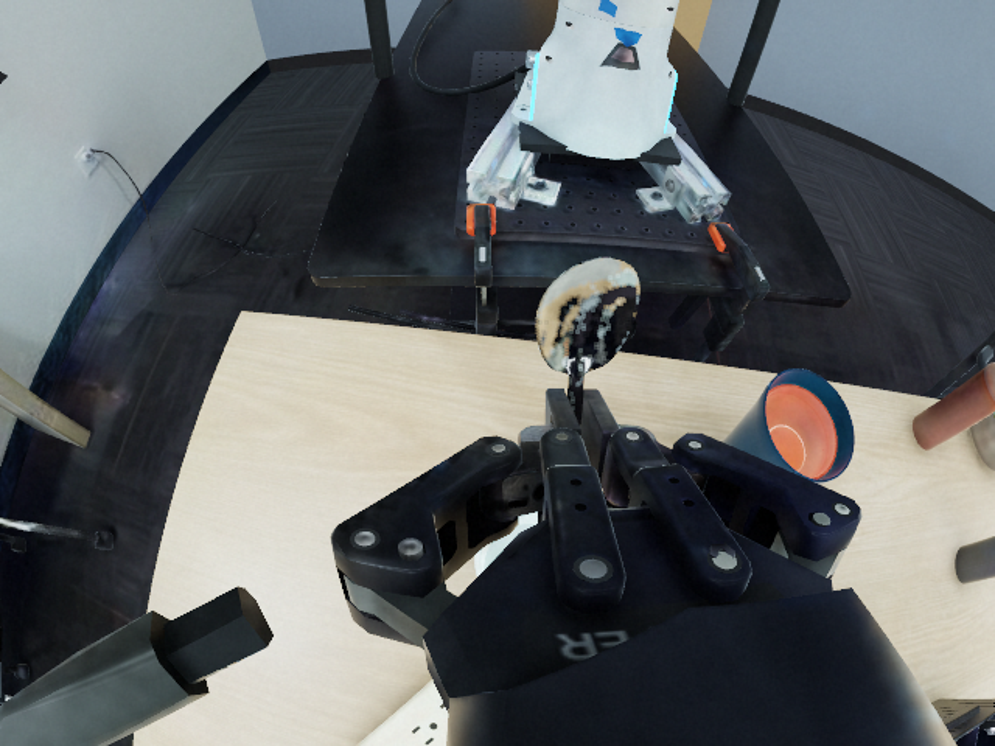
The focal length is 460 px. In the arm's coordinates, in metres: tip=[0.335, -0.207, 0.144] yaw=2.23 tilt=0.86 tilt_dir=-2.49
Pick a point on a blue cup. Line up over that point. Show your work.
Blue cup: at (751, 440)
Where the gripper would land: (526, 511)
Offset right in the picture ≈ 0.153 m
Offset up in the picture ≈ 0.023 m
Picture right, in the arm's axes = (cos(yaw), sin(yaw)) = (cos(2.23), sin(2.23)) = (-0.612, 0.790)
Picture up, in the arm's axes = (-sin(yaw), cos(yaw)) = (-0.790, -0.612)
Move = offset right × picture right + offset up × picture up = 0.153 × (-0.612, 0.790) + 0.023 × (-0.790, -0.612) = (-0.112, 0.107) m
Target = tip + move = (0.335, -0.207) + (-0.112, 0.107) = (0.223, -0.100) m
Length of the move = √((-0.112)² + 0.107²) = 0.155 m
Already lined up (within 0.02 m)? 0.155 ≥ 0.02, so no
